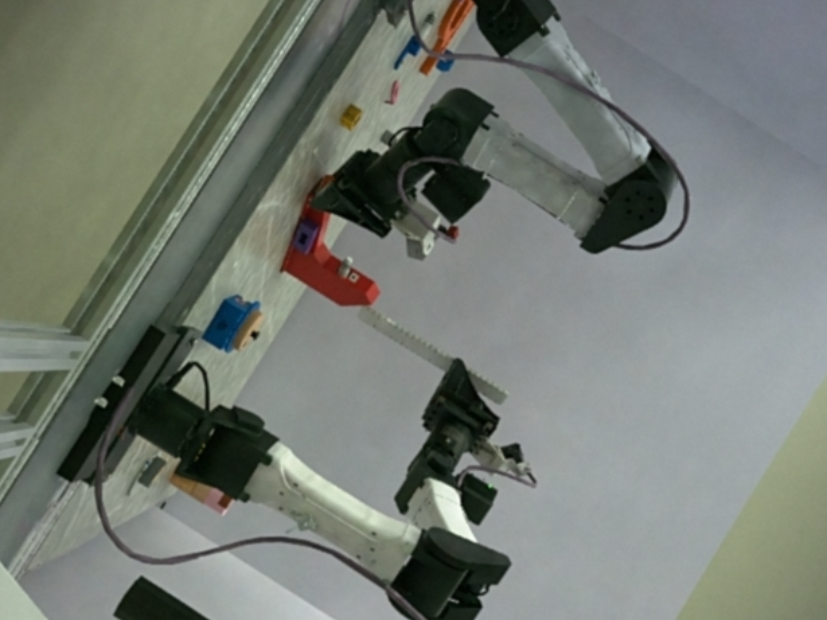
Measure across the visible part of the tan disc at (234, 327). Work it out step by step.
Real size ≈ 7.4 cm
Endpoints: (222, 349), (250, 301)
Apparent size = √((250 - 222)² + (349 - 301)²) = 56 px
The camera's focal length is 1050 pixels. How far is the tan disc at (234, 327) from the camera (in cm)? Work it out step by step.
Distance = focal length × real size / apparent size = 1050 × 7.4 / 56 = 138.8 cm
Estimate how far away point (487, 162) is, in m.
1.276
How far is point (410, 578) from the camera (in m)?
1.165
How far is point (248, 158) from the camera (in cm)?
104.8
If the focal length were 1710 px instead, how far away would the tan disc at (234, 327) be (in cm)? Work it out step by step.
Distance = focal length × real size / apparent size = 1710 × 7.4 / 56 = 226.0 cm
